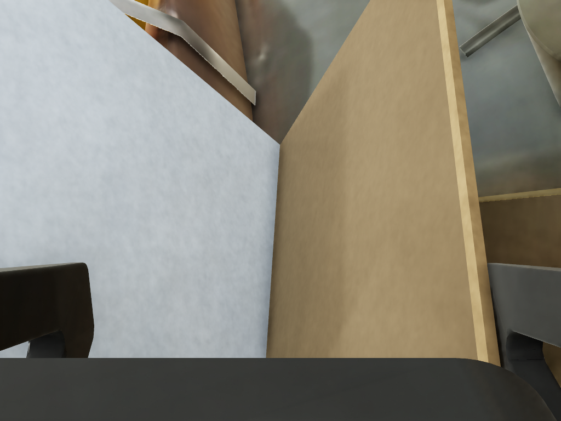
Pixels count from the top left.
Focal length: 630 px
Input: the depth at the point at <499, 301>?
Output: 10.2 cm
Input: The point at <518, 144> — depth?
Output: 24.1 cm
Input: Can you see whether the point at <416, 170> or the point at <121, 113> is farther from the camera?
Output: the point at <121, 113>
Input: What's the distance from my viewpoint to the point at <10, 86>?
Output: 15.1 cm
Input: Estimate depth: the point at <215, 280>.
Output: 19.6 cm
